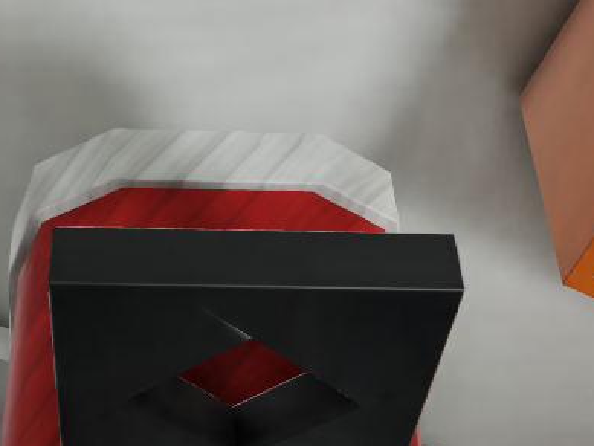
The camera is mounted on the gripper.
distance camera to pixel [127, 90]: 18 cm
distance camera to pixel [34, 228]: 11 cm
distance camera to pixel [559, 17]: 17 cm
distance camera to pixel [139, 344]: 7 cm
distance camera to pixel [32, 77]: 18 cm
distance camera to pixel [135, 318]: 7 cm
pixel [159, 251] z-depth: 7 cm
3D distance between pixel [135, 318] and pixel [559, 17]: 12 cm
